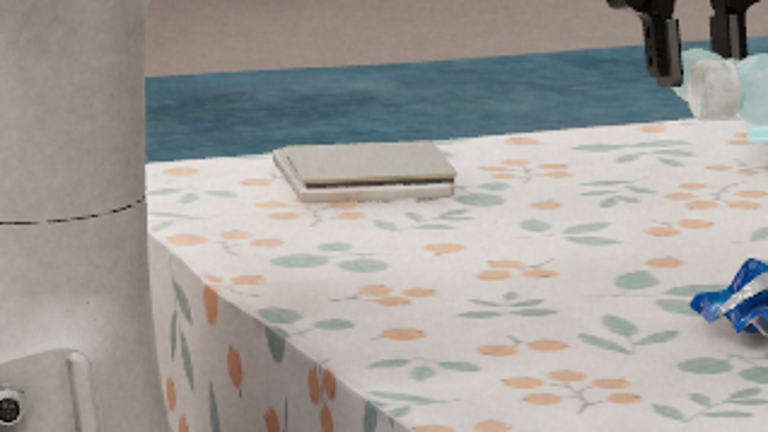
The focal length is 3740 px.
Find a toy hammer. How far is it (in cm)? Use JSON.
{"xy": [754, 80], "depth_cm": 197.1}
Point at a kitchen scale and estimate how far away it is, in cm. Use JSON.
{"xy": [332, 165], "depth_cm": 235.8}
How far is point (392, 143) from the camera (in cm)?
242.3
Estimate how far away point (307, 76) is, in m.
2.737
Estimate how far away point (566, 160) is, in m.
2.453
